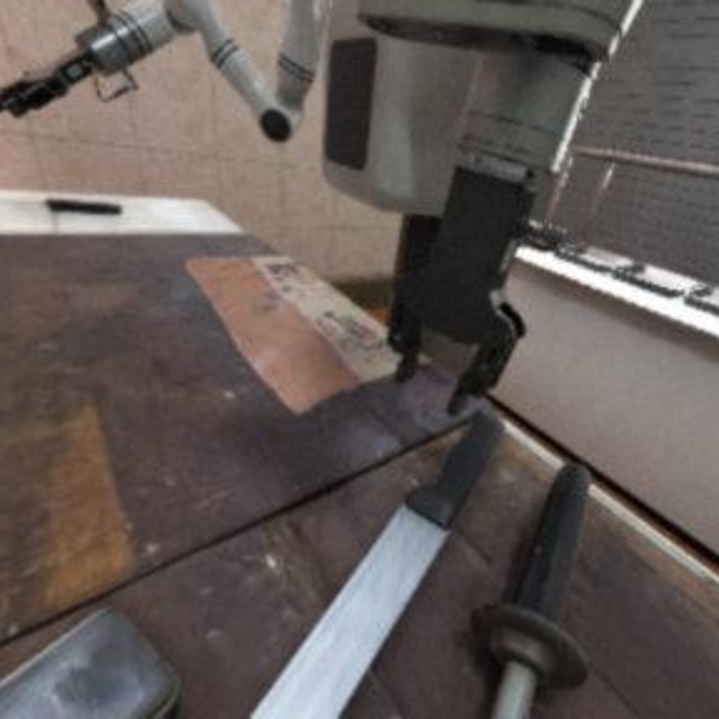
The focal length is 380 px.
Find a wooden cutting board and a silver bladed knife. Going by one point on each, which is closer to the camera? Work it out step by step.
Wooden cutting board: pixel (78, 465), depth ≈ 23.3 cm
Silver bladed knife: pixel (398, 560), depth ≈ 21.0 cm
Comparison: 21.0 < 23.3
Closer to the camera: silver bladed knife
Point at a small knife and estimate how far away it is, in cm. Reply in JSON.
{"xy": [106, 205], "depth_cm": 77.3}
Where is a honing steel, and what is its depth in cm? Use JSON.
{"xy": [530, 645], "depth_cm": 15.9}
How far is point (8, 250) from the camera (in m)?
0.476
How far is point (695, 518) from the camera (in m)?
1.386
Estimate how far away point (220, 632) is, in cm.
17.2
